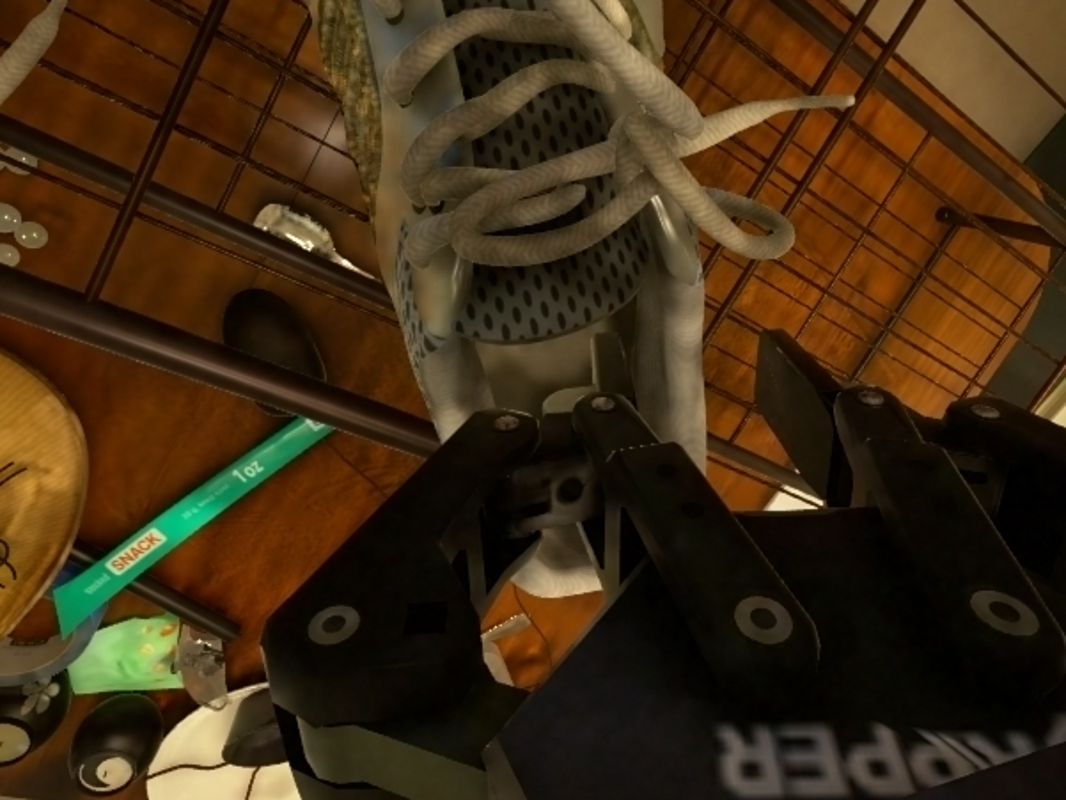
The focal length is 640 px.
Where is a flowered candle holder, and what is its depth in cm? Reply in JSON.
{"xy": [0, 710], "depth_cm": 51.3}
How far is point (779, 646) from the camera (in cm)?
6.4
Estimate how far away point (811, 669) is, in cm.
6.4
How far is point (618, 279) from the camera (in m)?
0.127
